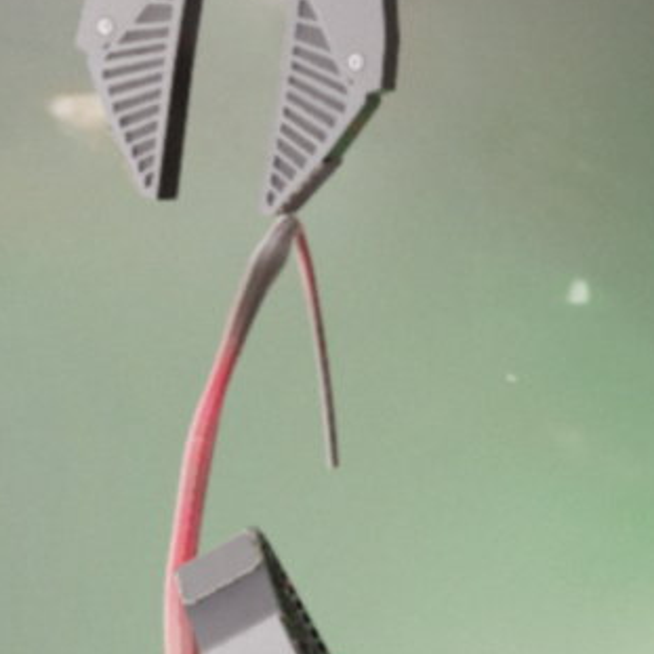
Q1. Depth of the point at x=268, y=652 from the viewer? Round it.
A1. 115 centimeters

Q2. I want to know how far the point at x=289, y=131 is from the camera. Round it.
A2. 117 centimeters

Q3. From where this photo was taken, how far away is the point at x=133, y=68? Round it.
A3. 118 centimeters

